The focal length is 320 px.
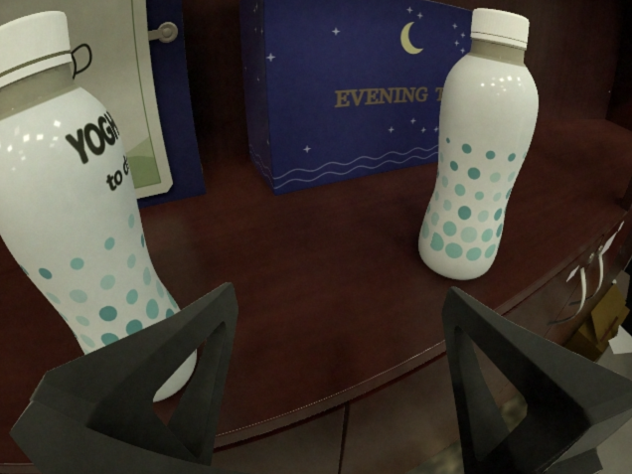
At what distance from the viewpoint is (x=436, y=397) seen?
28.4 cm

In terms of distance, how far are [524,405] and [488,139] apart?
1271mm

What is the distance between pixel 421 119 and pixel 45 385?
43.5 centimetres

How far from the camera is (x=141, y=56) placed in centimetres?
25.1

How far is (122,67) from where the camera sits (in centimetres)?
25.0

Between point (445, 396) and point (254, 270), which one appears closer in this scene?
point (254, 270)

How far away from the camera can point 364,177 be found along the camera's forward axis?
39.8cm

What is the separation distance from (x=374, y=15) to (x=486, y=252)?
0.880 feet

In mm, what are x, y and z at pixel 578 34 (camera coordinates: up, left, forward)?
(627, -815, 603)

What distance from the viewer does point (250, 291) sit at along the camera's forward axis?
0.24 m

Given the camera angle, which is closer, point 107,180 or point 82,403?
point 82,403

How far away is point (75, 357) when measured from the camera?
18.2 centimetres

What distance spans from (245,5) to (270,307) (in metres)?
0.33

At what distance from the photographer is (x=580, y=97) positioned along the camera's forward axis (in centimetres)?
77.1

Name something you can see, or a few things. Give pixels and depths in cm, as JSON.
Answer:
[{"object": "dark blue box", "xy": [386, 79], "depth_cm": 33.2}, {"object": "white bottle", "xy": [483, 86], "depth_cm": 15.6}, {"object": "carton", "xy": [604, 332], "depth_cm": 75.6}]

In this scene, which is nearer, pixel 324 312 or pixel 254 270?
pixel 324 312

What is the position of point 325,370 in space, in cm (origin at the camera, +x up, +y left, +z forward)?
(-8.3, -0.5, 18.7)

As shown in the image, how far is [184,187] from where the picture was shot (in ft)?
1.17
